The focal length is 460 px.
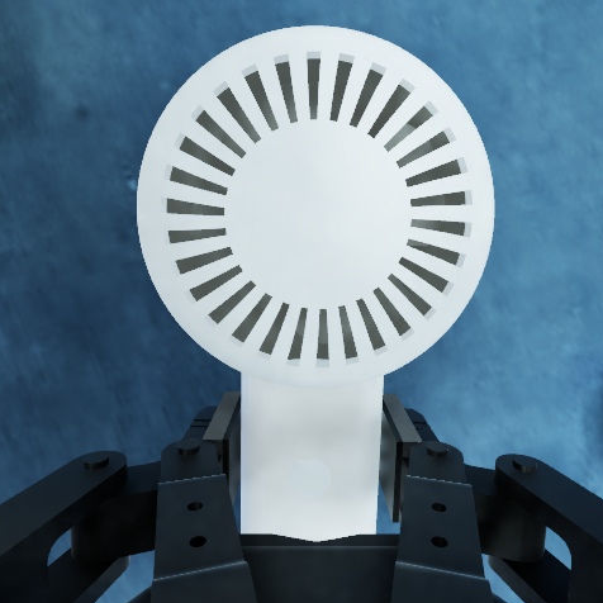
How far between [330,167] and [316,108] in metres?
0.029

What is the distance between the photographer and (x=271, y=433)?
0.129 m

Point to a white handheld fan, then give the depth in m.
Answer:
(308,177), 0.111 m

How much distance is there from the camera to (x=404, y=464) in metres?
0.113

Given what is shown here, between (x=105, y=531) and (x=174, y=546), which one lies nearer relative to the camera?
(x=174, y=546)

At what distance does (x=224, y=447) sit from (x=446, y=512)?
5.8 cm

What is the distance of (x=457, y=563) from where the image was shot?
66 millimetres

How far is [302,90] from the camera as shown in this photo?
4.32 inches

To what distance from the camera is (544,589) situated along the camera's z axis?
0.304ft

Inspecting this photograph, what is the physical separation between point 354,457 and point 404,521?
5.6 centimetres

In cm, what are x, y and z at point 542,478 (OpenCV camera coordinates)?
(5.1, 3.7, 9.7)

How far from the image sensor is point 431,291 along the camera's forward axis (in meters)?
0.118

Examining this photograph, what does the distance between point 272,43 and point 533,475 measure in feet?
0.376

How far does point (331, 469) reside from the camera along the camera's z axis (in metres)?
0.131

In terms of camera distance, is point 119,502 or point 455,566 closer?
point 455,566

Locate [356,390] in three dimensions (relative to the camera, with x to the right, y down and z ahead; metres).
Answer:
(0.015, 0.024, 0.127)

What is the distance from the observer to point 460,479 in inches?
3.81
